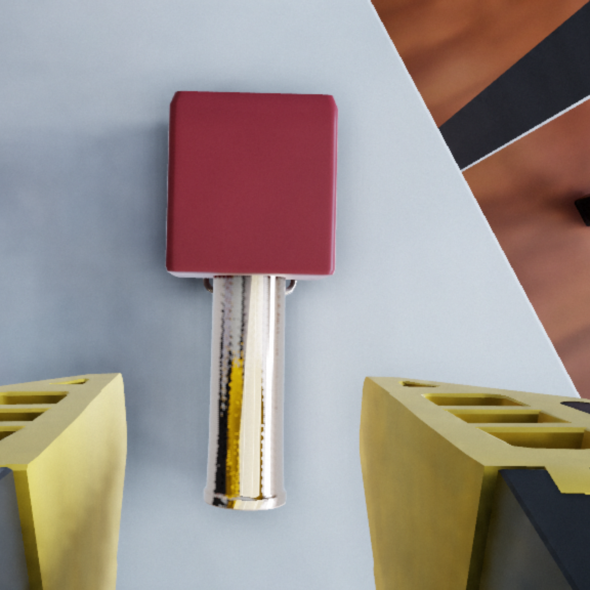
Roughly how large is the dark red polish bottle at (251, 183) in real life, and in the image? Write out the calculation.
True size: about 3.3 cm
Opposite edges: (250, 275), (254, 92)
Size in pixels = sqrt((254 - 250)^2 + (275 - 92)^2) = 183 px
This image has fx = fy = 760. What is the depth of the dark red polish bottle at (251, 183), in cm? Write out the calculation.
Depth = focal length * true size / size in pixels = 760 * 3.3 / 183 = 13.7 cm
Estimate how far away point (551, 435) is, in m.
0.077
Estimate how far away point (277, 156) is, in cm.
13.5
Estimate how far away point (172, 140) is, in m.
0.135
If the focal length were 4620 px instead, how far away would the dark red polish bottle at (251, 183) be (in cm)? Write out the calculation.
Depth = focal length * true size / size in pixels = 4620 * 3.3 / 183 = 83.3 cm
